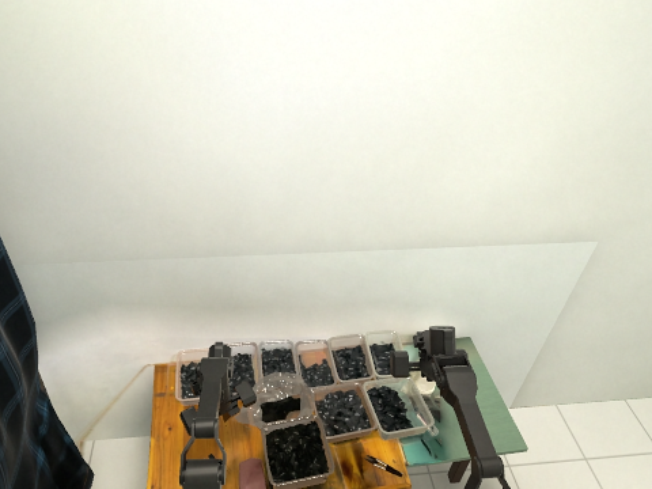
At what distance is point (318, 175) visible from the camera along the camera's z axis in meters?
1.28

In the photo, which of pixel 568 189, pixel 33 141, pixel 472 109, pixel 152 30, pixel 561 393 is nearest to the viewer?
pixel 152 30

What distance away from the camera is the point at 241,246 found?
1.39 m

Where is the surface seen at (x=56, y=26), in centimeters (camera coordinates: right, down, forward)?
(-51.3, -41.5, 97.2)

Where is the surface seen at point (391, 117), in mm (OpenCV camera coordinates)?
(150, -291, 1209)

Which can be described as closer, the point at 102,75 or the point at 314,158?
the point at 102,75

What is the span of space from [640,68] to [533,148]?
0.28m

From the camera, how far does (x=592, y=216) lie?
151.0cm

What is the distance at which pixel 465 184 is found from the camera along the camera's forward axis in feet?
4.48

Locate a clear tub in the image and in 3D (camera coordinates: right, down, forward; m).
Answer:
(359,433), at (0.090, 0.520, 1.445)

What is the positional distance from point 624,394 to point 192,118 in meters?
2.04

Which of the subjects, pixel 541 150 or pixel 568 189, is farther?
pixel 568 189

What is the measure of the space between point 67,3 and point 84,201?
0.45 meters

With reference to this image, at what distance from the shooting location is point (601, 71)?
3.991ft

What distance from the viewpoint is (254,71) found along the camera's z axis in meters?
1.09

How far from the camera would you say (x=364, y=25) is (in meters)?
1.06

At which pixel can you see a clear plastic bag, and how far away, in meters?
(270, 393), 1.479 meters

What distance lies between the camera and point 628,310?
1.82 metres

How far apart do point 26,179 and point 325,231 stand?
2.399 feet
